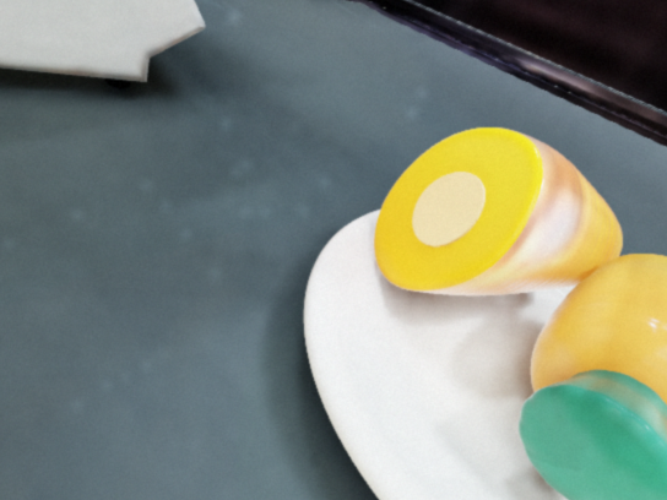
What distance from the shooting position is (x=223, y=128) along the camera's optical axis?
146mm

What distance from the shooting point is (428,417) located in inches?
2.77

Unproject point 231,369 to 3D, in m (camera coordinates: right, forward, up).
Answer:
(-0.017, 0.074, -0.020)

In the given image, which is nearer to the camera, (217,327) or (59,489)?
(59,489)

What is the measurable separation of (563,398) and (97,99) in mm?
144

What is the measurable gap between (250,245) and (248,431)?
4.6cm

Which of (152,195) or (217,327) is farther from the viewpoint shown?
(152,195)

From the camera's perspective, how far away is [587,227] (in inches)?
3.07

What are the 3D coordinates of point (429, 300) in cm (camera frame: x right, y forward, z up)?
(2.1, 9.6, -1.2)

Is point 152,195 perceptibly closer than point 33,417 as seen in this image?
No

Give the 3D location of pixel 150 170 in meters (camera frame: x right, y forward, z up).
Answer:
(-0.046, 0.115, 0.019)

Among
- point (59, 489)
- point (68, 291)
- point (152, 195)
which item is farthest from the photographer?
point (152, 195)

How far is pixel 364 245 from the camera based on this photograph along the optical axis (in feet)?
0.308

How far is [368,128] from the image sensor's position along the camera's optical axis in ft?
0.600

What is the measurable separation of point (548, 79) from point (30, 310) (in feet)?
1.330

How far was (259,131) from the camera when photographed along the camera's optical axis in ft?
0.496

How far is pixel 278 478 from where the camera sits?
6.1 centimetres

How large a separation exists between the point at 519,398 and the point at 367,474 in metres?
0.041

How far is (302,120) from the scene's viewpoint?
0.169 metres

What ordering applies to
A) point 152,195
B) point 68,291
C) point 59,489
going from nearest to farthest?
point 59,489
point 68,291
point 152,195

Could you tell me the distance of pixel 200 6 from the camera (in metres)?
0.262

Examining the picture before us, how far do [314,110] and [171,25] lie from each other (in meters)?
0.060
